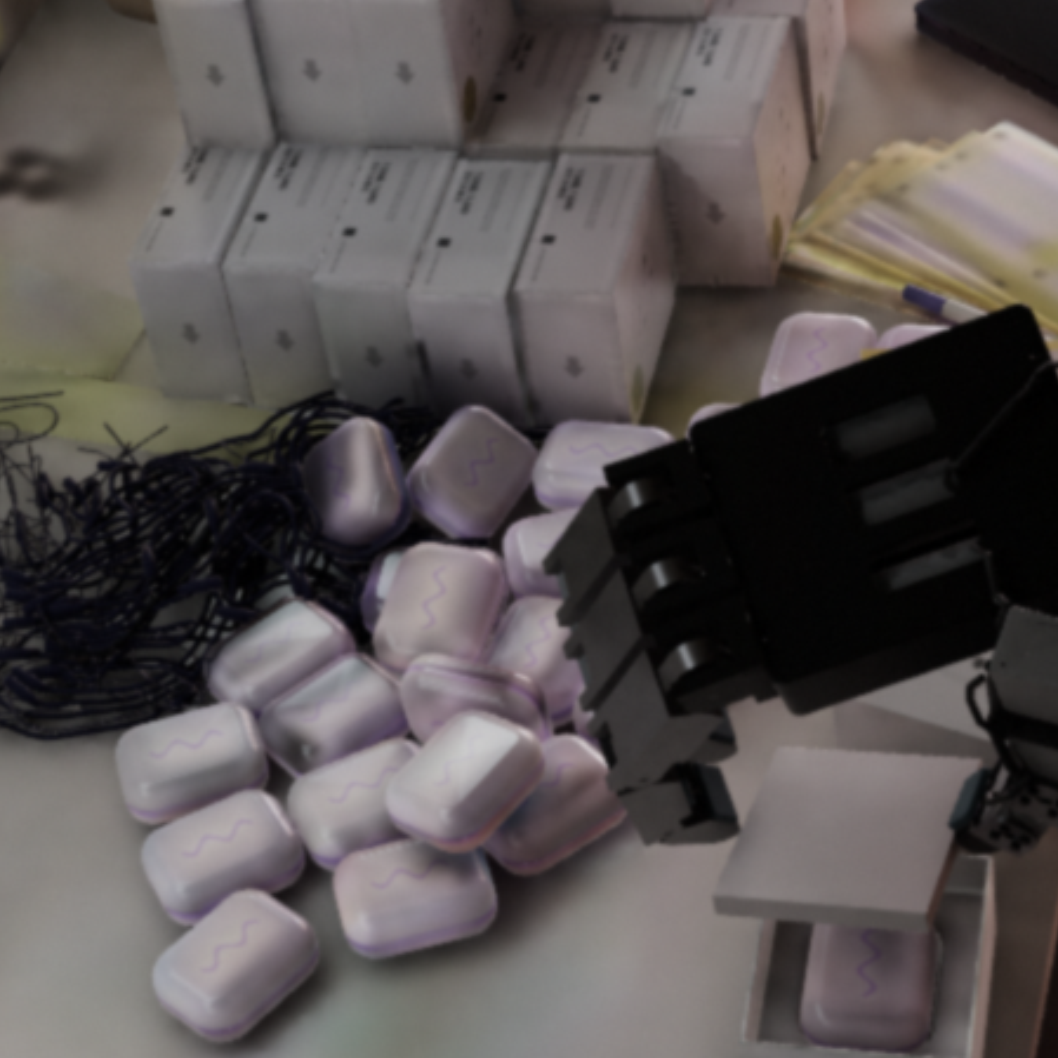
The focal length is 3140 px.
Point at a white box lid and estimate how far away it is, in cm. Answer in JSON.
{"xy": [830, 818], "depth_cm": 114.6}
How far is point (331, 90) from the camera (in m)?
1.50
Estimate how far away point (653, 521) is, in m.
1.06
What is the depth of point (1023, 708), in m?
1.01
